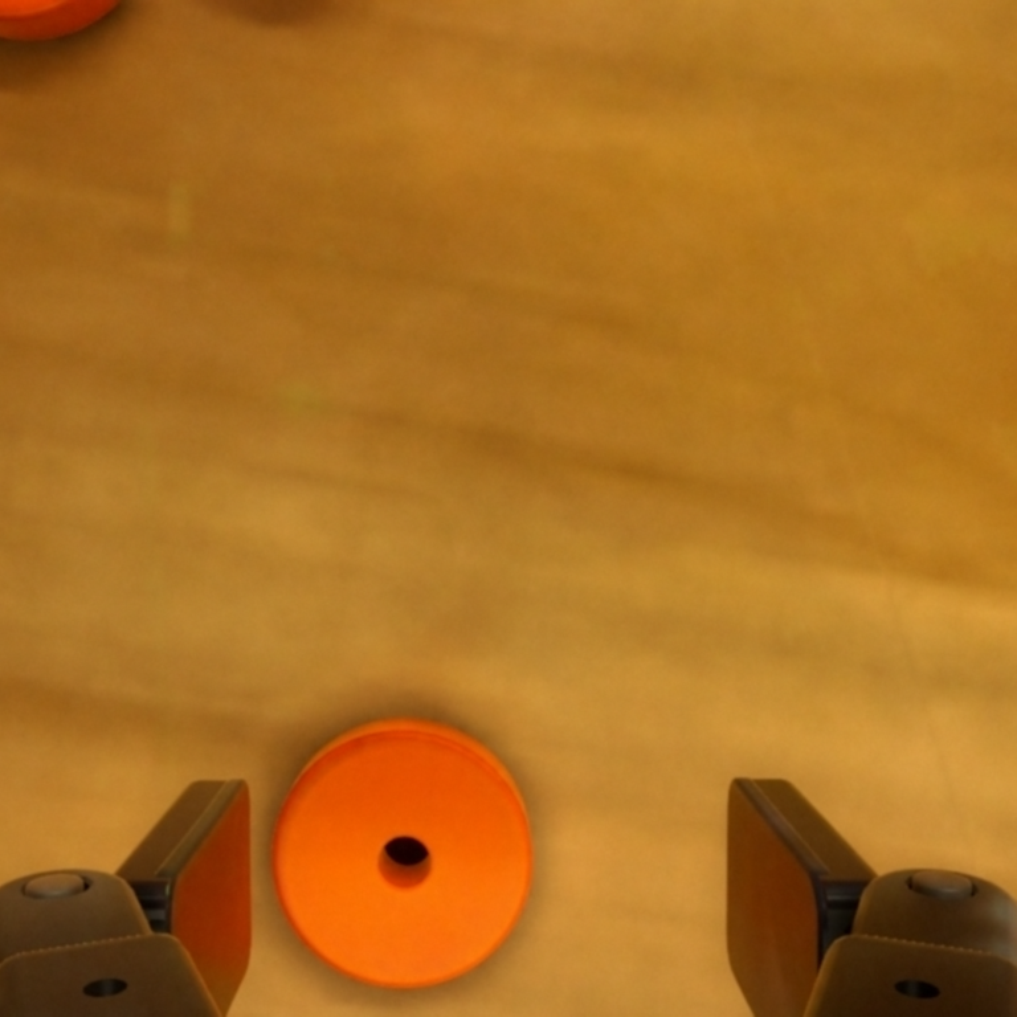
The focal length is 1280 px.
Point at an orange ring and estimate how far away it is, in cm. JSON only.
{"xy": [474, 895], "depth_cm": 18.1}
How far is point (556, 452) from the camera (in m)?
0.189
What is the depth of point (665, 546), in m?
0.190
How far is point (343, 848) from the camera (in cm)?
18.1
